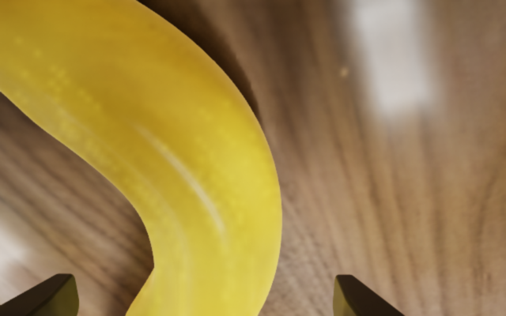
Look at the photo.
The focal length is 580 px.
Is the target, the surface at (308, 213), left or right of where the fingers are? Easy: right.
aligned with the surface at (349, 226) within 0.8 in? Return a boolean. false
Based on this wrist cam shot, is the surface at (349, 122) left of where the TCP is now? Return a boolean. false
how far do the fingers have to go forward to get to the surface at (349, 122)
No need to be exact. 1 in forward.
